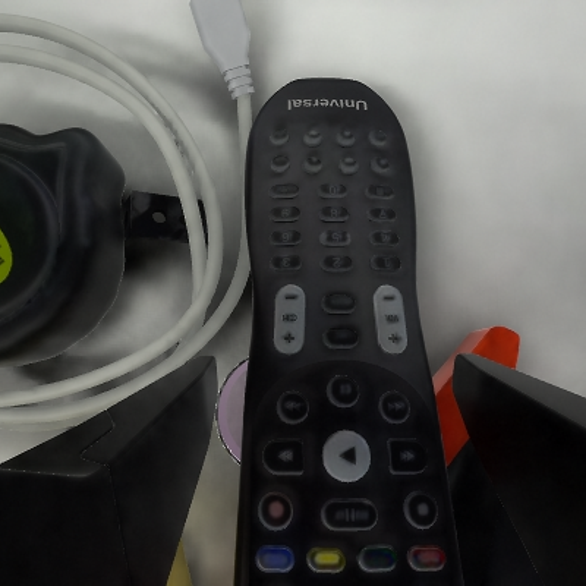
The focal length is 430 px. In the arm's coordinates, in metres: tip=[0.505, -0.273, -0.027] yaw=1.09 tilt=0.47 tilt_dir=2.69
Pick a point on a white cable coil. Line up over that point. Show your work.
White cable coil: at (216, 24)
Going straight down, the gripper lands at: (329, 371)
Offset right in the image ≈ -0.033 m
Offset up in the image ≈ 0.110 m
Image right, in the arm's axes = (cos(yaw), sin(yaw)) = (cos(1.09), sin(1.09)) = (0.462, 0.887)
Image up, in the arm's axes = (-sin(yaw), cos(yaw)) = (-0.887, 0.462)
Move = offset right × image right + offset up × image up = -0.033 × (0.462, 0.887) + 0.110 × (-0.887, 0.462) = (-0.113, 0.022) m
Goal = tip + move = (0.505, -0.273) + (-0.113, 0.022) = (0.392, -0.251) m
Distance to move = √((-0.113)² + 0.022²) = 0.115 m
Lined up before the move (within 0.02 m)? 0.115 ≥ 0.02, so no
